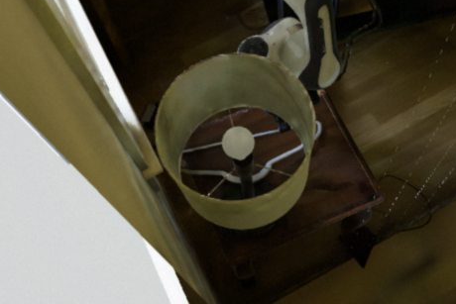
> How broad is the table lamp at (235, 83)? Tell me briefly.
12.4 in, roughly.
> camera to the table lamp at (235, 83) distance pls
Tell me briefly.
Its depth is about 44.7 in.
